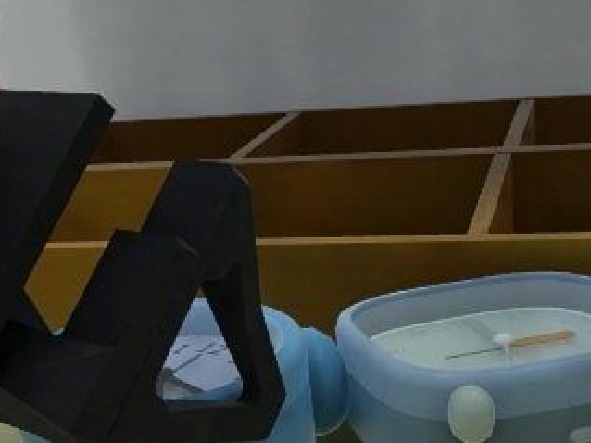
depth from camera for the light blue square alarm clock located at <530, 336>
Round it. 0.30 metres
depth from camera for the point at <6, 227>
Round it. 0.20 metres
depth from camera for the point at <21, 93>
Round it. 0.23 metres
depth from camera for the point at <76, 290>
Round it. 0.40 metres
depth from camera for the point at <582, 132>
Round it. 0.59 metres
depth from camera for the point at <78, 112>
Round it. 0.21 metres
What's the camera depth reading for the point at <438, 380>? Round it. 0.27 metres
